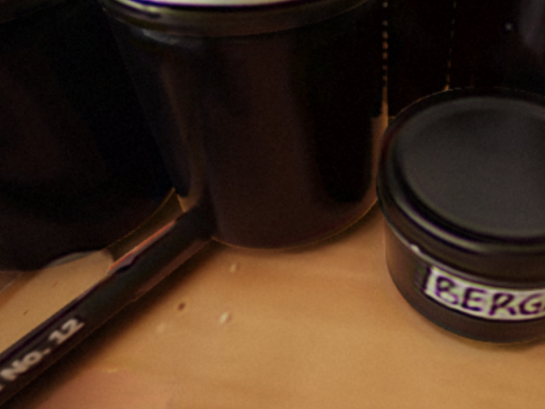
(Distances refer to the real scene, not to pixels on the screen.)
Q: What's the spatial distance between point column 36, row 369 and point column 394, row 237? No need to be exact.
A: The segment joining point column 36, row 369 and point column 394, row 237 has a length of 4 inches.
Q: Depth reading at point column 143, row 281? No need to be exact.
A: The distance from the camera to point column 143, row 281 is 6 inches.
Q: i need the depth for point column 394, row 237
No need to be exact.
A: Point column 394, row 237 lies at roughly 5 inches from the camera.
Q: Give me the depth of point column 5, row 203. No need to be exact.
A: The z-distance from the camera to point column 5, row 203 is 6 inches.
Q: please estimate depth for point column 414, row 292
No need to be exact.
A: Point column 414, row 292 appears at a camera distance of 5 inches.
Q: Quick one: depth of point column 67, row 243? No need to be exact.
A: Measured from the camera, point column 67, row 243 is 6 inches away.
Q: Is point column 36, row 369 set back farther from the camera than point column 537, row 303?
A: Yes.
